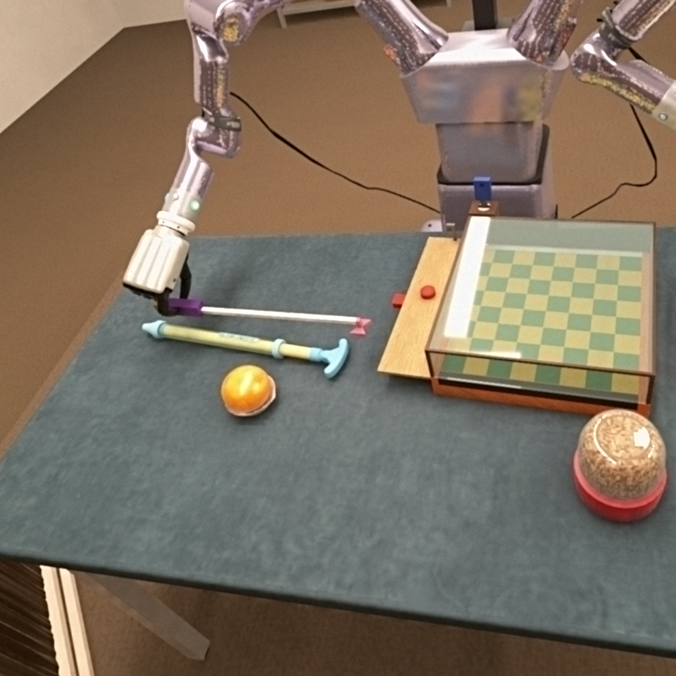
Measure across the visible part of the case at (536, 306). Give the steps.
Real size ~ 40.2 cm
Endpoints: (408, 290), (655, 322)
Apparent size = sqrt((655 - 408)**2 + (322 - 290)**2) = 249 px
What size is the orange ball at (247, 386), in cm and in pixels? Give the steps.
Real size ~ 7.5 cm
Endpoints: (228, 406), (263, 371)
Apparent size = sqrt((263 - 228)**2 + (406 - 371)**2) = 49 px
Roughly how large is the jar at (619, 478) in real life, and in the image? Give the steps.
Real size ~ 13.7 cm
Endpoints: (619, 408), (619, 521)
Apparent size = 521 - 408 = 113 px
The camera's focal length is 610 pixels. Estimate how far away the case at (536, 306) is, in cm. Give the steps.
Depth = focal length * real size / apparent size = 610 * 40.2 / 249 = 98.5 cm
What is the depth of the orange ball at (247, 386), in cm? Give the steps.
Depth = focal length * real size / apparent size = 610 * 7.5 / 49 = 93.4 cm
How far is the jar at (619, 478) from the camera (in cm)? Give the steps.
Depth = focal length * real size / apparent size = 610 * 13.7 / 113 = 74.0 cm
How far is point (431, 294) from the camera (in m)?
1.021
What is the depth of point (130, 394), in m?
1.050
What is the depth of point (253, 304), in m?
1.161
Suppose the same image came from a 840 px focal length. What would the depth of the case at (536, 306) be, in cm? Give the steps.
Depth = focal length * real size / apparent size = 840 * 40.2 / 249 = 135.6 cm
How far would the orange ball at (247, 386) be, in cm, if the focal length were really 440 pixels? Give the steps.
Depth = focal length * real size / apparent size = 440 * 7.5 / 49 = 67.3 cm
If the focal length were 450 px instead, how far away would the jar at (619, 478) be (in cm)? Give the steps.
Depth = focal length * real size / apparent size = 450 * 13.7 / 113 = 54.6 cm
